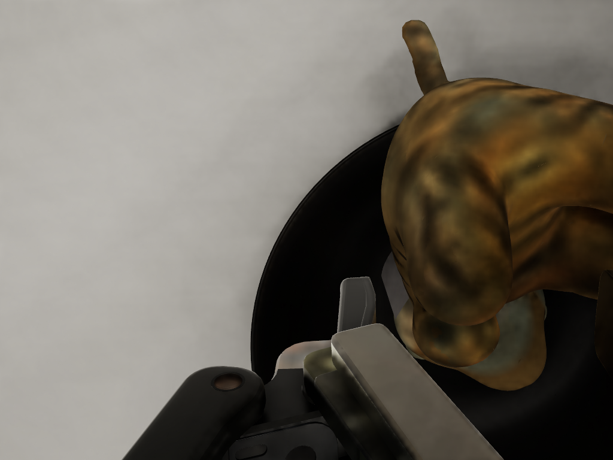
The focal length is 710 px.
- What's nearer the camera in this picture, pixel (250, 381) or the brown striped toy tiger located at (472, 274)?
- Pixel (250, 381).
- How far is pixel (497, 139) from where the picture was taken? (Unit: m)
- 0.187 meters.
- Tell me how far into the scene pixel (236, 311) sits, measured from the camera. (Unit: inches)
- 12.3 inches.
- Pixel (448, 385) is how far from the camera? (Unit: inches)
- 12.1 inches.
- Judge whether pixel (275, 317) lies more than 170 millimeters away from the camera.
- Yep.
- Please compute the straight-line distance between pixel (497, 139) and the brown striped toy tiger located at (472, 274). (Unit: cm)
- 4.0 centimeters.
